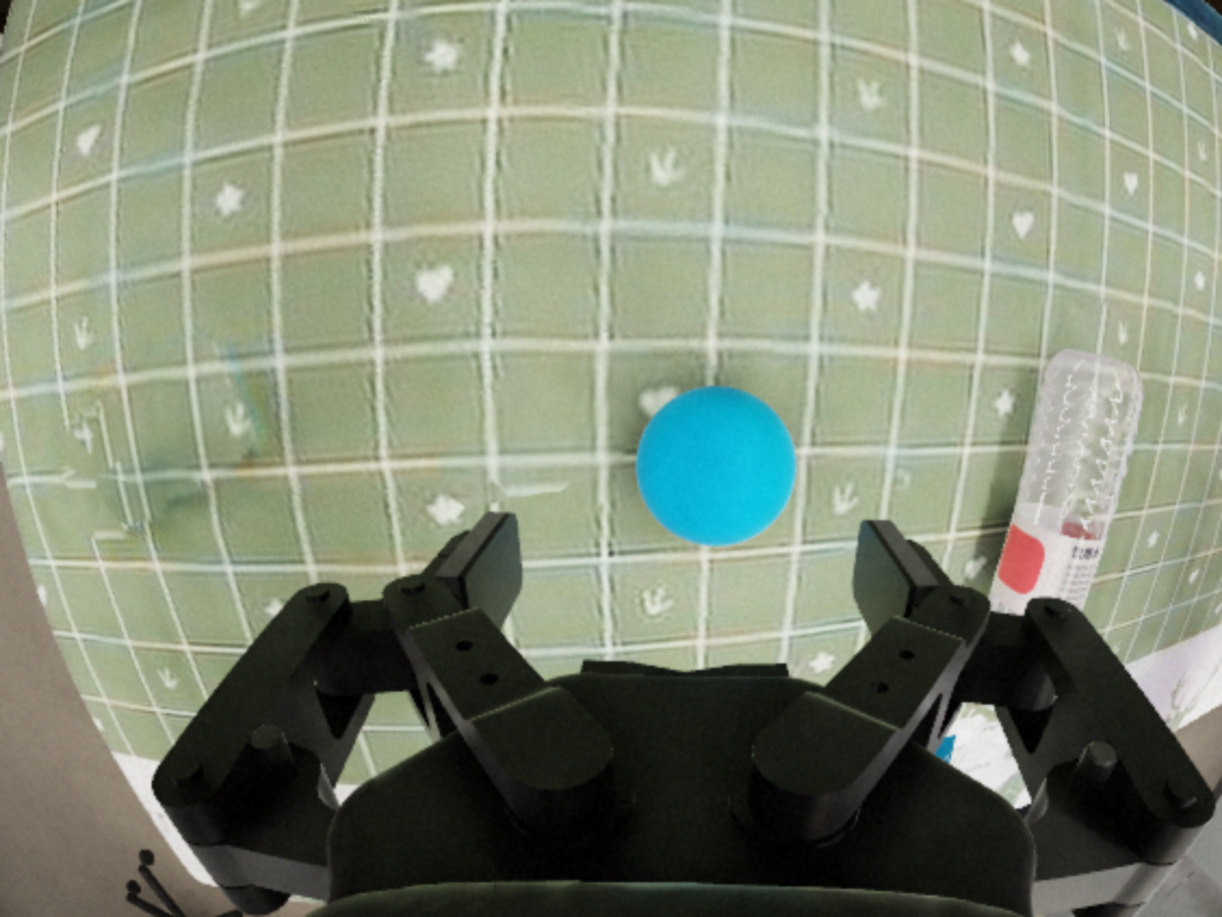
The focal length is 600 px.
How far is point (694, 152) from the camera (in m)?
0.22
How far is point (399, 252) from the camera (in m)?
0.21
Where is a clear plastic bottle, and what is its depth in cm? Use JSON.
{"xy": [1043, 538], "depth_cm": 27.6}
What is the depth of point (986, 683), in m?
0.10
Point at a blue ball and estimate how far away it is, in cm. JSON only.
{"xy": [724, 447], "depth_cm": 20.6}
